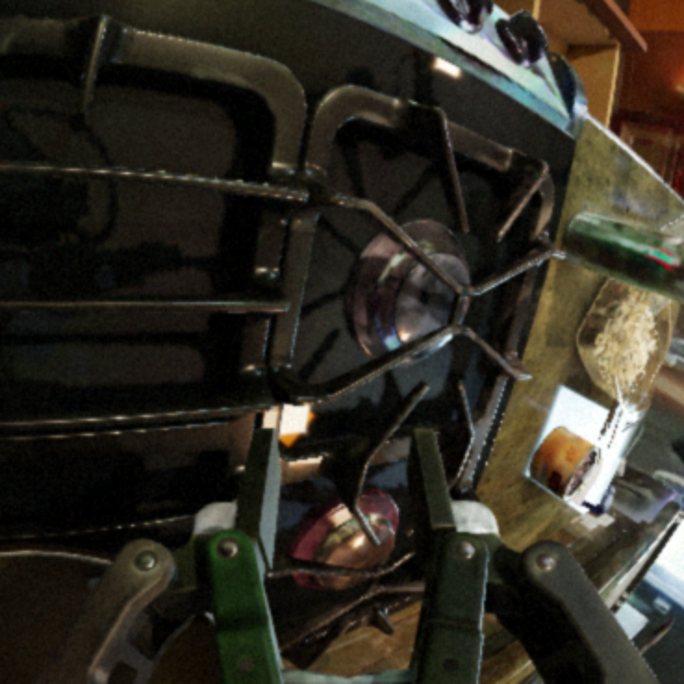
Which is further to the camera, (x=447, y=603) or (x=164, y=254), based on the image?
(x=164, y=254)

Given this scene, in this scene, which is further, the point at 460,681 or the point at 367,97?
the point at 367,97

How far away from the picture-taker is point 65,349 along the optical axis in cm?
21.0

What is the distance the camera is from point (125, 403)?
9.38 inches

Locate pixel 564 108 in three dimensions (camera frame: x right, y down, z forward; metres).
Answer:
(0.200, -0.211, 0.352)

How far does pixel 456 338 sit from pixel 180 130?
10.25 inches

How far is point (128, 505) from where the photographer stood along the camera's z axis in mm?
260

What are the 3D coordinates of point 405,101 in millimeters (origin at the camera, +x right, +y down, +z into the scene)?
(34, -132, 231)

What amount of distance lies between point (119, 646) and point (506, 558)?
9.2 cm

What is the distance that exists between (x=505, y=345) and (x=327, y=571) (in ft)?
0.739

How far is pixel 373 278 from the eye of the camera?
0.294 m

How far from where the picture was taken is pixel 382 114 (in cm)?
23.0

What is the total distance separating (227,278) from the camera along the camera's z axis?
24.8 centimetres

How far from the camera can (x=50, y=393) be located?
0.212m

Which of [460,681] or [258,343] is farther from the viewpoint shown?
[258,343]

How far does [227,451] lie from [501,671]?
15.52 inches

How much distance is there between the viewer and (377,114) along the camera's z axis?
0.228 metres

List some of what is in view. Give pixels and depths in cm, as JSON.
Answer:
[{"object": "stove knob", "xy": [462, 0], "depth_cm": 26.6}, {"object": "grate", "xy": [119, 438], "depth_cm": 21.4}, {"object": "orange jar", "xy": [557, 464], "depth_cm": 52.3}, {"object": "dark green cylinder", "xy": [681, 264], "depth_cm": 31.2}]
